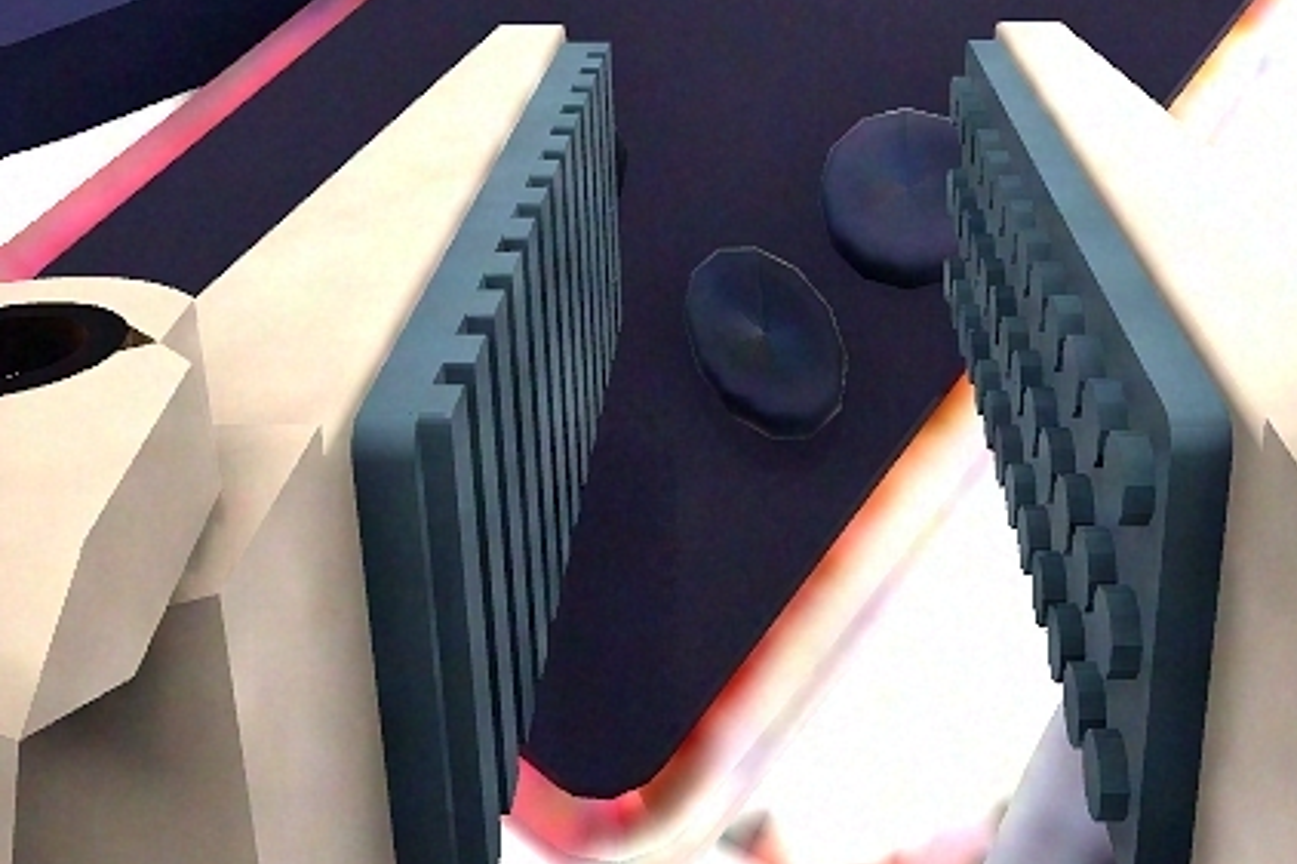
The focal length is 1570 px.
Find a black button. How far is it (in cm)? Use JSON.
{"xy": [742, 302], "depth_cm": 12.0}
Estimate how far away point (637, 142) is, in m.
0.133
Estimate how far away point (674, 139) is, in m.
0.133
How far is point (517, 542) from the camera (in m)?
0.062
